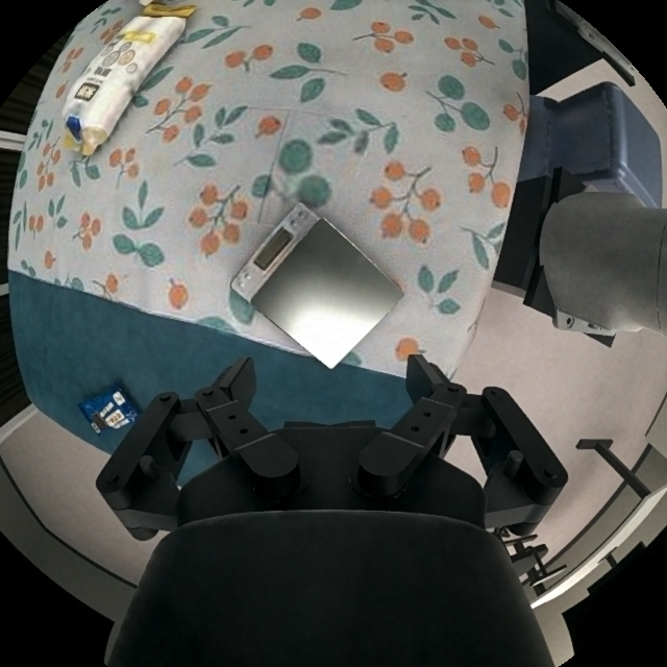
Range to the point at (443,279) in inches?

Maybe 9.7 in.

More than 7 in between the camera and the kitchen scale located at (309,250)? True or false?

True.

Give the range difference of the point at (40,323) relative to the point at (463,412). Answer in inches.

6.1 in more distance.

Seen from the camera, which is farther off, the point at (213,166) or the blue cookie packet located at (100,409)?

The blue cookie packet located at (100,409) lies farther out.

How far off is the point at (189,91) from whoever took this picture in inches?

7.1 in, roughly.

What's the z-distance of the point at (316,500) from the camera in inches?

About 2.3 in from the camera.

